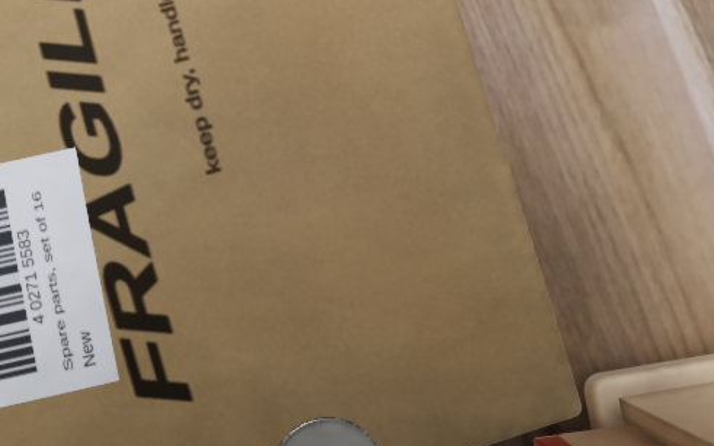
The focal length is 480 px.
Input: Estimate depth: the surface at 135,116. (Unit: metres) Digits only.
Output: 0.100
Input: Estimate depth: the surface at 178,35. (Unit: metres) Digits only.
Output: 0.102
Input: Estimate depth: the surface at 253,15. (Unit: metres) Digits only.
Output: 0.104
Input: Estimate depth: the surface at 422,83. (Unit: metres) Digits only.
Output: 0.106
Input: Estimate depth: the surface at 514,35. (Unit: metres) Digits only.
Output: 0.201
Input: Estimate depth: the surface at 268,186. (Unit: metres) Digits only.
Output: 0.102
